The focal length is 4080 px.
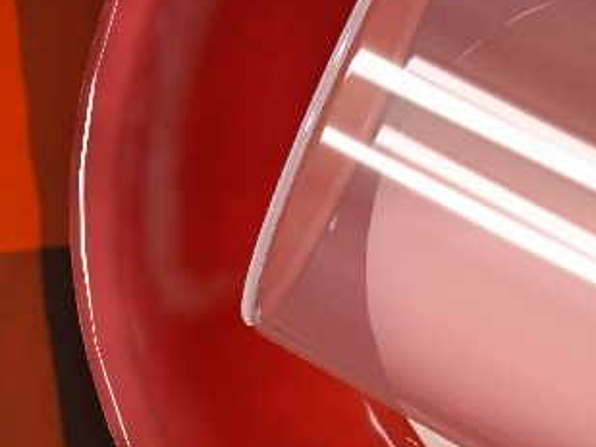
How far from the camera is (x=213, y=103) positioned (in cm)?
56.5

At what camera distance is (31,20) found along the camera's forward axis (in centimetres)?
59.4

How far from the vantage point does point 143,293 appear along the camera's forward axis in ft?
1.776

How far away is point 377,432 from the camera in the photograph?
22.83 inches

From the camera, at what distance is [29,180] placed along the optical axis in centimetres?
59.0

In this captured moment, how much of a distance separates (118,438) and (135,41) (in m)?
0.053

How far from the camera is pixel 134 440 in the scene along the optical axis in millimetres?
524

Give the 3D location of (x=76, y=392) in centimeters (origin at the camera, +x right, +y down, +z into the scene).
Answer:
(-3.2, 2.4, 58.5)

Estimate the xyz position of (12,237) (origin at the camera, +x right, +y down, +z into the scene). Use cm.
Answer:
(-4.1, 0.2, 58.9)

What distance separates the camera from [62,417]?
0.584 metres

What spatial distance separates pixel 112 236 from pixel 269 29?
55 mm

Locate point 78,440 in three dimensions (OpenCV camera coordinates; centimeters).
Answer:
(-3.1, 3.1, 58.4)

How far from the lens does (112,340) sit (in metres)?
0.526

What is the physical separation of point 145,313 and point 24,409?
50 millimetres

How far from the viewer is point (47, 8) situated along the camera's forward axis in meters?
0.594
